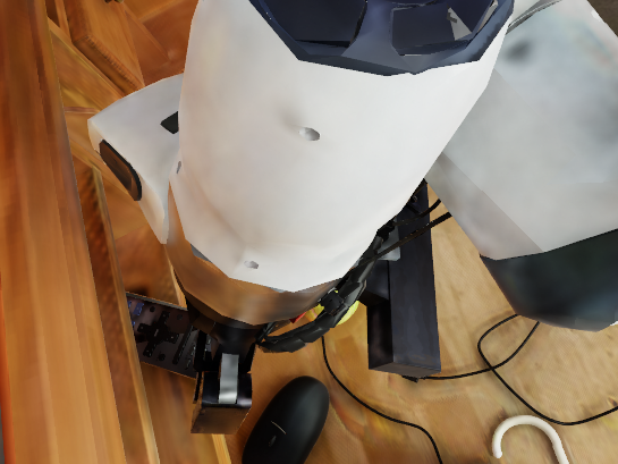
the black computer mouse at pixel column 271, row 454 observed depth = 555 millimetres
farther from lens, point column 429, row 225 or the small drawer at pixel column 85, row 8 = The small drawer at pixel column 85, row 8
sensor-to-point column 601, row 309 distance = 200 millimetres
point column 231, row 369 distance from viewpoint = 337 millimetres
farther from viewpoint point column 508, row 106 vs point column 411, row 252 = Point column 411, row 252
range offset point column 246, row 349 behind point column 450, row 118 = 180 millimetres
